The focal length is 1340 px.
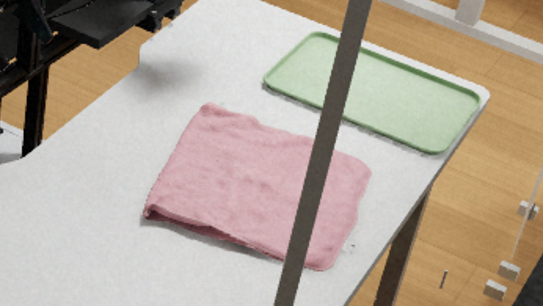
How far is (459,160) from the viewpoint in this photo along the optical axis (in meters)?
3.83

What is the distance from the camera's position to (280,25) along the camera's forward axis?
106.77 inches

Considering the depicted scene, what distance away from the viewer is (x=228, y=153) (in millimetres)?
2275

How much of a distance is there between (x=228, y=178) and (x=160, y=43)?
45.2cm

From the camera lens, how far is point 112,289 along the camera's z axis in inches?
76.94

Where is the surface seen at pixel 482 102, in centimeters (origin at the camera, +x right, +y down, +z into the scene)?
(40.9, -9.7, 260.7)

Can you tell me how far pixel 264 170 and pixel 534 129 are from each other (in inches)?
77.46

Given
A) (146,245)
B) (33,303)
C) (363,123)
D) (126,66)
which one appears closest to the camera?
(33,303)

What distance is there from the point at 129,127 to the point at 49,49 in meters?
0.25

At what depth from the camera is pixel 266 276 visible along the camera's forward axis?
2045 mm

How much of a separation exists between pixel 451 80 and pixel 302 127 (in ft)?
1.30

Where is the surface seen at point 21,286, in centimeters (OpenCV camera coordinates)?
(-36.2, 19.3, 192.3)

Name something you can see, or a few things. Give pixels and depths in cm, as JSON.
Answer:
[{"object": "green tray", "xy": [380, 96], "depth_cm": 255.0}]

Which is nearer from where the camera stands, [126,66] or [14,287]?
[14,287]

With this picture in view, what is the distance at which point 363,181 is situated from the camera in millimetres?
2296

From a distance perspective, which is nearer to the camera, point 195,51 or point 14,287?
point 14,287

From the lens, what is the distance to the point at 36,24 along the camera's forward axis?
1.99m

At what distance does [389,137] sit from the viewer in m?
2.43
